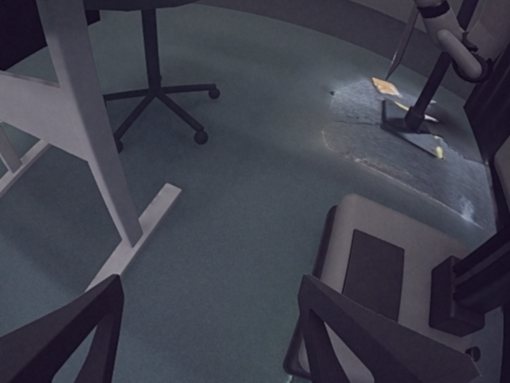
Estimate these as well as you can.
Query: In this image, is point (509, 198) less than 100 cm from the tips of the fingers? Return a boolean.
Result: True
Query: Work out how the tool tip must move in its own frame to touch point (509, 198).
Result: Right by 41.2 cm, down by 2.0 cm, forward by 13.2 cm
